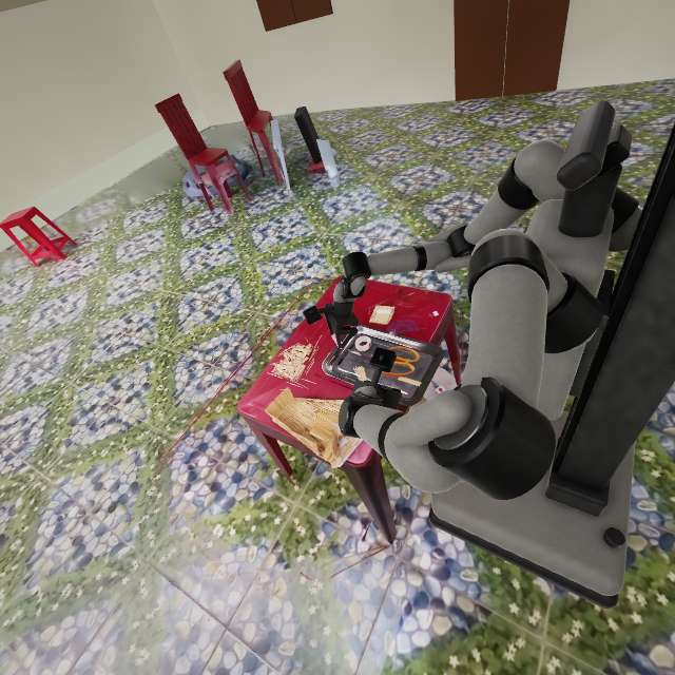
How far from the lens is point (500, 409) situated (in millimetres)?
284

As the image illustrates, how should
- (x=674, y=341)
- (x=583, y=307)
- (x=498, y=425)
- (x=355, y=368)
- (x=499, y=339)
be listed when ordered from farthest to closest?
(x=355, y=368)
(x=674, y=341)
(x=583, y=307)
(x=499, y=339)
(x=498, y=425)

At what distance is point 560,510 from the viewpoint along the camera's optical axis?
39.03 inches

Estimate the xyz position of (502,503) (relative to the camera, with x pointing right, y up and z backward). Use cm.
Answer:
(46.3, -46.6, -103.7)

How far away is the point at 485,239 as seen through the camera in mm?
474

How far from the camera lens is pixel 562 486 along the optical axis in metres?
0.954

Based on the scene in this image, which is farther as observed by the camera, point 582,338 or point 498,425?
point 582,338

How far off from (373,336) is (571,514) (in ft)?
2.335

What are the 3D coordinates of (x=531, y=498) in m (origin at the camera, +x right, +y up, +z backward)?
(0.539, -0.448, -1.029)

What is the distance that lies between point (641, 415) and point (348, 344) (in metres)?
0.718

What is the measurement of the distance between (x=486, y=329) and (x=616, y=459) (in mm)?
698

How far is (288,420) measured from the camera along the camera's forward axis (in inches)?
39.14

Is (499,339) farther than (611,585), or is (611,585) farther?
(611,585)

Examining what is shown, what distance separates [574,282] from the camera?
0.463 meters

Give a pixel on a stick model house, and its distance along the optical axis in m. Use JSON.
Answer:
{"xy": [320, 420], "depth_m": 0.975}

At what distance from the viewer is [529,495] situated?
103.5 centimetres

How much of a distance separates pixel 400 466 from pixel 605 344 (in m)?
0.484

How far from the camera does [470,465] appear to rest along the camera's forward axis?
0.938ft
